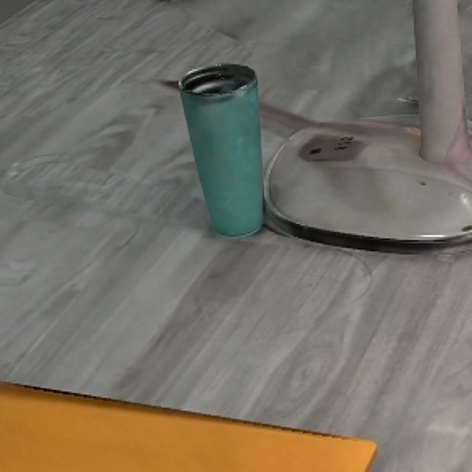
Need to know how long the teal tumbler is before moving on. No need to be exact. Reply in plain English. I'd guess 0.2 m.
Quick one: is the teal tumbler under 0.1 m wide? Yes.
